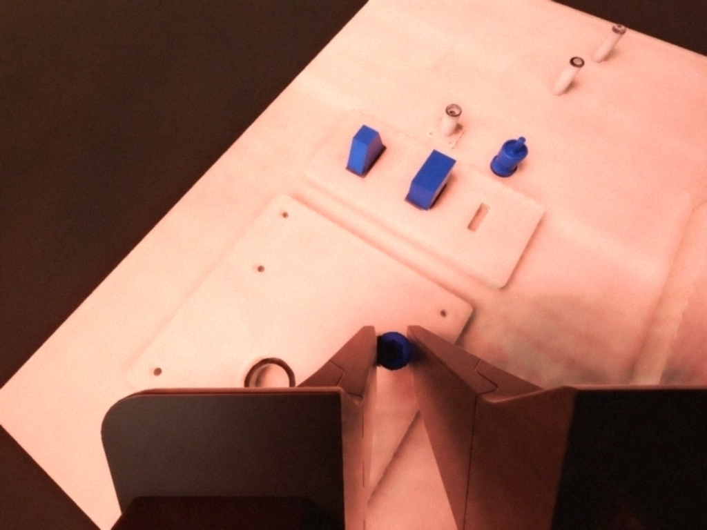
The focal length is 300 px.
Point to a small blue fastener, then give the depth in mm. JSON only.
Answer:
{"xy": [399, 357], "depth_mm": 103}

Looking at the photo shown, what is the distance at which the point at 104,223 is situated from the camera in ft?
0.559

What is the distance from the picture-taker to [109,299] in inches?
5.87

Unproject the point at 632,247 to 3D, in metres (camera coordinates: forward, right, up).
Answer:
(0.150, 0.140, 0.009)

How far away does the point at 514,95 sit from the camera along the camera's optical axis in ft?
0.601

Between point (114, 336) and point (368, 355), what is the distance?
0.445ft

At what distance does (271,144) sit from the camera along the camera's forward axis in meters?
0.177

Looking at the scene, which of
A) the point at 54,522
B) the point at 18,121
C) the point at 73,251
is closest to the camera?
the point at 54,522

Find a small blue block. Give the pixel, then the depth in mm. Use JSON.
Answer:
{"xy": [370, 142], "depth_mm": 144}

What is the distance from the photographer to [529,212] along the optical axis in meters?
0.148

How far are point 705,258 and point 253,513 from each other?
197mm

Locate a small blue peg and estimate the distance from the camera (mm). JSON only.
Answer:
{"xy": [511, 152], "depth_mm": 154}

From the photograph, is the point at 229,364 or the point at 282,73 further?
the point at 282,73

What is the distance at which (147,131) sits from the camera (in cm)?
19.1

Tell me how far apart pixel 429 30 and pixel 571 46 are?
0.092 meters

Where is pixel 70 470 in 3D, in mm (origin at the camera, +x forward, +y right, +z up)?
(126, -119, -86)

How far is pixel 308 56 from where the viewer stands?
20.7 cm

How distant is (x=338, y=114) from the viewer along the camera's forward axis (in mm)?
182

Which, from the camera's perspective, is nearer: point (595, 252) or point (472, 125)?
point (595, 252)

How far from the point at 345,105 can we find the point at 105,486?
0.725 ft
